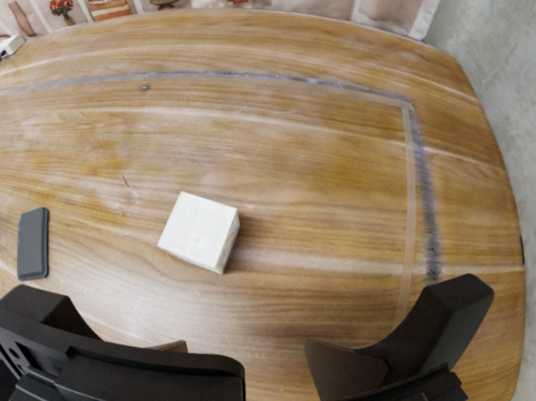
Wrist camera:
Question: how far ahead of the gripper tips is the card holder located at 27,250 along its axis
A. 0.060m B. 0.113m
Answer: B. 0.113m

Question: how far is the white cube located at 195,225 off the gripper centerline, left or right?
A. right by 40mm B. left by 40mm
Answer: B. left by 40mm

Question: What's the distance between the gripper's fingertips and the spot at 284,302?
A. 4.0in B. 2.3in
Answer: A. 4.0in

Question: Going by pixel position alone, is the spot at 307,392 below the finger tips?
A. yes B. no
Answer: A. yes

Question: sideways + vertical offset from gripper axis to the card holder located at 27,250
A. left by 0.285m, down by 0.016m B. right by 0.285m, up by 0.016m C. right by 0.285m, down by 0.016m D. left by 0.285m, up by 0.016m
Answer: A. left by 0.285m, down by 0.016m

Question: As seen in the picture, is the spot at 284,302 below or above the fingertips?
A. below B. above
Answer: B. above

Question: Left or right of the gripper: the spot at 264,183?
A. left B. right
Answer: B. right

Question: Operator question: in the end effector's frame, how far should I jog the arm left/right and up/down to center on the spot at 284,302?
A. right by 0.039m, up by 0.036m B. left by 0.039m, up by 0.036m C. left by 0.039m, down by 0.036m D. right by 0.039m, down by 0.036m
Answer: D. right by 0.039m, down by 0.036m

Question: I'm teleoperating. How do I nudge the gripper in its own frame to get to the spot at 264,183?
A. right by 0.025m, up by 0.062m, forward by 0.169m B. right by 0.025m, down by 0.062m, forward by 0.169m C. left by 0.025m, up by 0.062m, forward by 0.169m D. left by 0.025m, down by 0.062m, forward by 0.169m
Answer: A. right by 0.025m, up by 0.062m, forward by 0.169m

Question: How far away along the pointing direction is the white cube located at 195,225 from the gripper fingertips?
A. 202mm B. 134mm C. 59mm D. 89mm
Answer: D. 89mm

